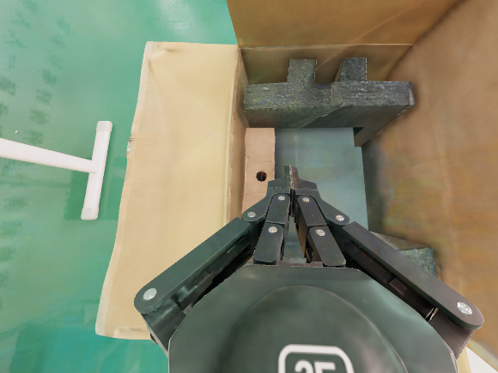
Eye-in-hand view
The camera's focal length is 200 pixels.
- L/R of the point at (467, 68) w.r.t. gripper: right
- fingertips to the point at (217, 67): left by 10.0cm, up by 8.1cm and forward by 17.6cm
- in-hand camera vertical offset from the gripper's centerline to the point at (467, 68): up by 8.0cm
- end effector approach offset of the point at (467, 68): 10.2cm
